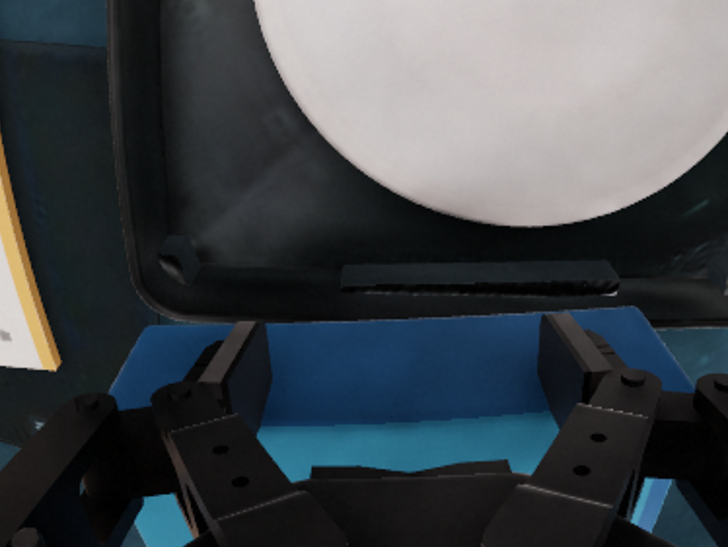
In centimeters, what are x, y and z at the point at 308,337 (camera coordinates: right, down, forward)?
(-1.7, 1.9, 17.4)

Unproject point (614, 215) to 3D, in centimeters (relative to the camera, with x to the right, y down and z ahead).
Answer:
(11.0, -2.5, 23.9)

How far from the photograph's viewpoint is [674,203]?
0.772 ft

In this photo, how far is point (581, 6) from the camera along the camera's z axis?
195 millimetres

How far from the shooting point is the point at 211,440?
0.277 ft

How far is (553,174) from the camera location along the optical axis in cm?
21.6

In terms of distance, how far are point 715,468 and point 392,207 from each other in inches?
6.61

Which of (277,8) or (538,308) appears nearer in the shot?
(277,8)

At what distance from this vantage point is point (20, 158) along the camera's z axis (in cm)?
23.3

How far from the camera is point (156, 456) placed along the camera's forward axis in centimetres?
10.5

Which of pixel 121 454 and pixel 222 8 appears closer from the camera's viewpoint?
pixel 121 454

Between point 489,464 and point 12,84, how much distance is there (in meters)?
0.244

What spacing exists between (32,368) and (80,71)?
17.2cm

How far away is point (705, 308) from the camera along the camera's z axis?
22.9cm

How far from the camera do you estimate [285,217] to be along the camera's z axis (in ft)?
0.794

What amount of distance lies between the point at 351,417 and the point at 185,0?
0.163m

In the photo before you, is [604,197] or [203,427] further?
[604,197]
